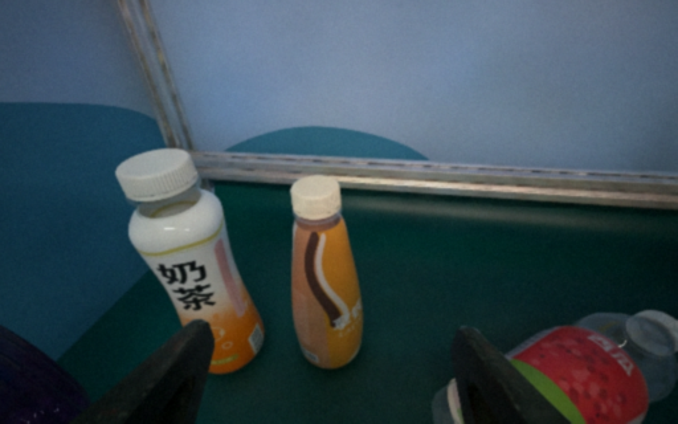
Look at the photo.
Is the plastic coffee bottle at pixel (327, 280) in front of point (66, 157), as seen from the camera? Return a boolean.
true
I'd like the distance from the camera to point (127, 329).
About 0.295 m from the camera.
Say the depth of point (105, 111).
0.352 m or so.
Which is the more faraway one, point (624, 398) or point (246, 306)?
Point (246, 306) is more distant.
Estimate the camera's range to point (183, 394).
Roughly 0.084 m from the viewpoint.
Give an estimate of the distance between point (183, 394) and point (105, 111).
Straight line: 0.390 m.
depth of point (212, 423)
Point (212, 423) sits about 0.224 m away.
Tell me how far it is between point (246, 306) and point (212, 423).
Somewhere around 0.085 m.
